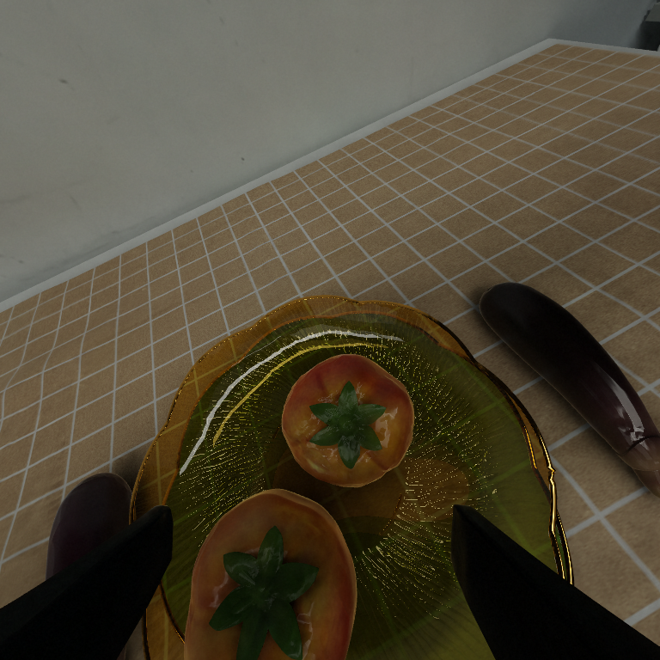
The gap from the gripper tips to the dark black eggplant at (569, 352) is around 19cm.
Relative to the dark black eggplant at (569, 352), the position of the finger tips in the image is lower.
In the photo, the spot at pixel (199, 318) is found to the left of the gripper.
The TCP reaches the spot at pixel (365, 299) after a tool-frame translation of 4cm to the right, 10cm up and 18cm forward.
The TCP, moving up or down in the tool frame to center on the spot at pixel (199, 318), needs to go 8cm up.
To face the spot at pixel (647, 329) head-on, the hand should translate 26cm to the right and 7cm up.
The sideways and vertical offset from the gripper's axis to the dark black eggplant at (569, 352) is 17cm to the right and 6cm up.
